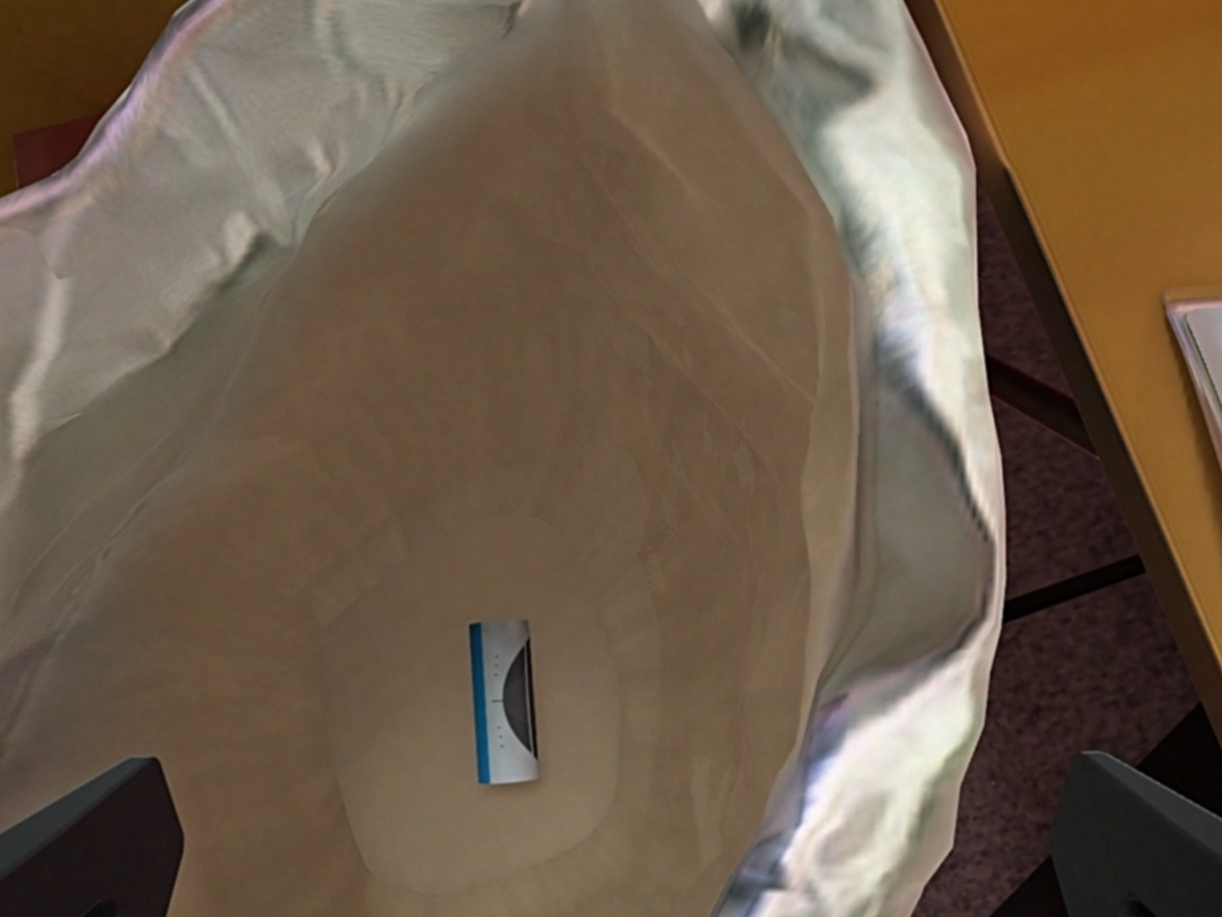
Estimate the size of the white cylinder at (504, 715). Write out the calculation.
Actual size ≈ 12.3 cm
Opposite edges: (499, 621), (509, 783)
Size in the image = √((509 − 499)² + (783 − 621)²) = 162 px
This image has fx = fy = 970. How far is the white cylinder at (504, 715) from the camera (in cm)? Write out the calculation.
Depth = focal length × actual size / size in the image = 970 × 12.3 / 162 = 73.6 cm
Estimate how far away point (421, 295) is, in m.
0.510
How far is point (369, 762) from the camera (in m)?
0.785
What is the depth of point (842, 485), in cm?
22.6
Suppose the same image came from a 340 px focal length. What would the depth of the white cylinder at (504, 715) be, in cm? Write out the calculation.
Depth = focal length × actual size / size in the image = 340 × 12.3 / 162 = 25.8 cm
